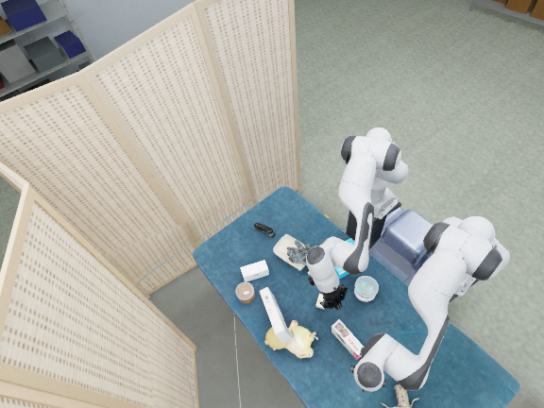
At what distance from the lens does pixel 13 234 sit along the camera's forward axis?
838mm

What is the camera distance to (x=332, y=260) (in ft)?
4.252

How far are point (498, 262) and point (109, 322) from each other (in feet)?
4.114

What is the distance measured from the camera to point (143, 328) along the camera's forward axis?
59.59 inches

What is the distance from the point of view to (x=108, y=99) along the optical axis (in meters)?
1.373

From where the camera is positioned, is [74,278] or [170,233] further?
[170,233]

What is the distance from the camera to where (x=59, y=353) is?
91.2 centimetres

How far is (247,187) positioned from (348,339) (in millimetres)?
1319

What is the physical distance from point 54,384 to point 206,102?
137.4cm

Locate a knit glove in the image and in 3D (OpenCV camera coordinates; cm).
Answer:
(294,256), at (10.6, 25.3, 172.3)

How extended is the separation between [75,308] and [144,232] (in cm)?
103.7

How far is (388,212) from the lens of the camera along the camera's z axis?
189.4 cm

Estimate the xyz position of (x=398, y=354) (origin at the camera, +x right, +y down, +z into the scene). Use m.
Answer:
(0.374, 0.448, 1.076)

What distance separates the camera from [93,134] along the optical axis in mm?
1440

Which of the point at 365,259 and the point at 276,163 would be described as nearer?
the point at 365,259

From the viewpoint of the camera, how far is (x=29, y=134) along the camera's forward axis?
130.0 cm

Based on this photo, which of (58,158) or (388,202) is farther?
(388,202)

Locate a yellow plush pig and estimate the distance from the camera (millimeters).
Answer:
[302,340], 1472 millimeters

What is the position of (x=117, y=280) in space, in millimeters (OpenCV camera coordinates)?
(-608, 303, 1366)

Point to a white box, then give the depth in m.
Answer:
[253,268], 1.719 m
